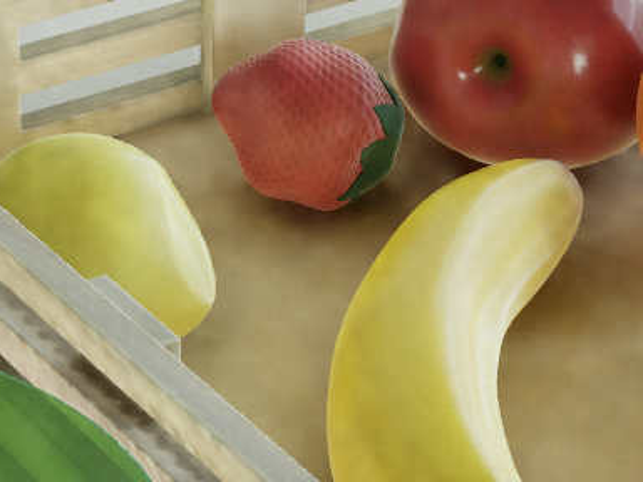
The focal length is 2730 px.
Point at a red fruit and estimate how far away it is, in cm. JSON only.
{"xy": [325, 149], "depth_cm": 68.1}
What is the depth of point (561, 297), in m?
0.67
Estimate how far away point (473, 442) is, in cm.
55.5
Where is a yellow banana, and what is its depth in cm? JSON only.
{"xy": [501, 246], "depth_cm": 62.5}
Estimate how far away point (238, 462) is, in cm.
52.3
